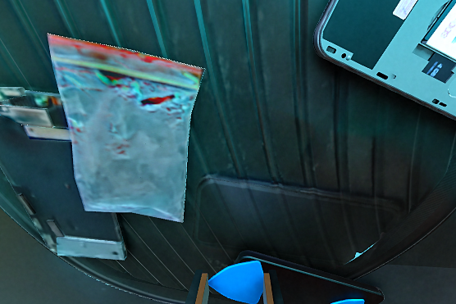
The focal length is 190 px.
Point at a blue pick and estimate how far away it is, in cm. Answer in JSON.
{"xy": [234, 283], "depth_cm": 10.6}
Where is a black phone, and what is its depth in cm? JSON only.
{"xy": [302, 293], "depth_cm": 17.5}
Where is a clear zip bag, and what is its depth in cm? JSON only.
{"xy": [121, 91], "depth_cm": 9.8}
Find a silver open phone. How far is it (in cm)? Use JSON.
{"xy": [348, 32], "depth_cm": 7.8}
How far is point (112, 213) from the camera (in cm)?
14.3
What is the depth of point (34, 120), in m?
0.11
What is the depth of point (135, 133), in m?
0.11
